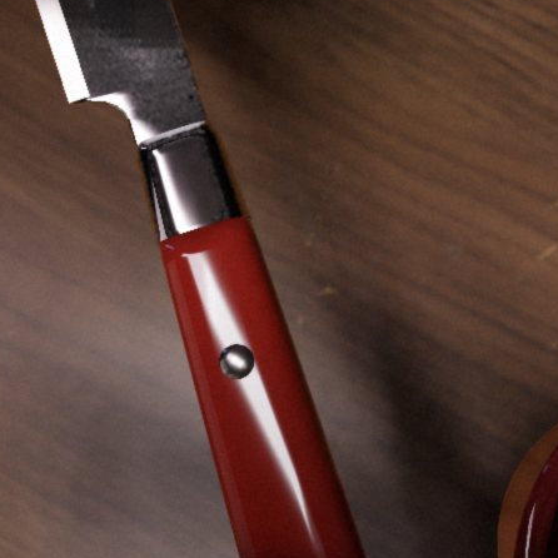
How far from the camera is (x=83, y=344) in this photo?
0.262 m

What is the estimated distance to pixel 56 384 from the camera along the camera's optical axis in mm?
261

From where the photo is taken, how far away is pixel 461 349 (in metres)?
0.246

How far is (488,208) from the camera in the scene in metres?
0.253

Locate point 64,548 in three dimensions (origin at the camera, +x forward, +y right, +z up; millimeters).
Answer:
(251, -64, -81)

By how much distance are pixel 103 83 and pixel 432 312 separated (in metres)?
0.149

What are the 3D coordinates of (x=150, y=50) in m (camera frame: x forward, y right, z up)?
(0.123, -0.018, 0.032)

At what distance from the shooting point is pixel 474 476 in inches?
9.39

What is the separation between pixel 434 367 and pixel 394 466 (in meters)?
0.031

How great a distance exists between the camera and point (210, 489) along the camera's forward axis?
9.79 inches

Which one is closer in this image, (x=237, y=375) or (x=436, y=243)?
(x=237, y=375)

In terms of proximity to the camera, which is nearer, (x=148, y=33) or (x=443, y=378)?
(x=148, y=33)

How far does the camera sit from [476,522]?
0.236 metres

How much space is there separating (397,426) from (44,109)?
150 mm

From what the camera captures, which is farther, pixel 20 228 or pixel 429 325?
pixel 20 228

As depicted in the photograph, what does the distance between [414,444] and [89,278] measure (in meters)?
0.112

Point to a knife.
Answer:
(119,40)

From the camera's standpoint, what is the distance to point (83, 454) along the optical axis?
25.6 cm
